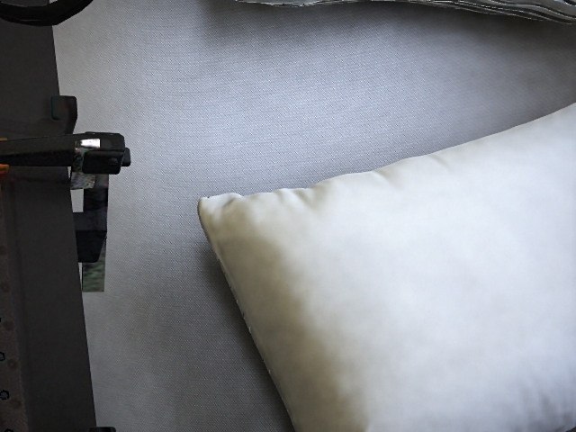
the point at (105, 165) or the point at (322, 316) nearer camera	point at (105, 165)
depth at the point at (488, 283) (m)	1.60
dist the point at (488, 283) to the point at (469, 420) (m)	0.11
